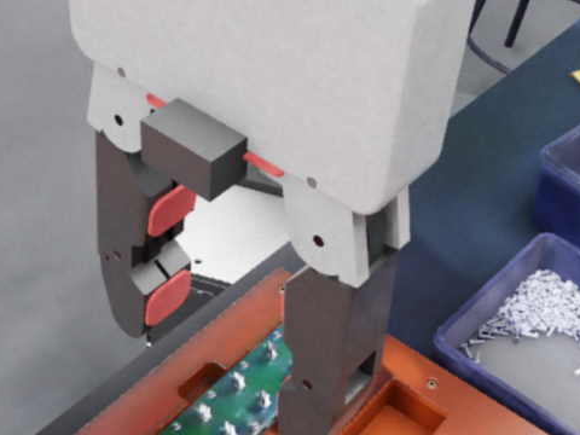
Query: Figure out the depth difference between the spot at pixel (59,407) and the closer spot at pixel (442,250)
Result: 784 mm
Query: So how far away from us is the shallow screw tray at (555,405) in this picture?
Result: 659 mm
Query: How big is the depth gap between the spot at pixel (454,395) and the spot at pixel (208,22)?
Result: 217 mm
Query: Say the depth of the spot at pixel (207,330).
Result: 643 mm
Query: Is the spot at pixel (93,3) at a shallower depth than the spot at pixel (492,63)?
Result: yes
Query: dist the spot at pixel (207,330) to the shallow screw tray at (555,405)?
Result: 235 mm
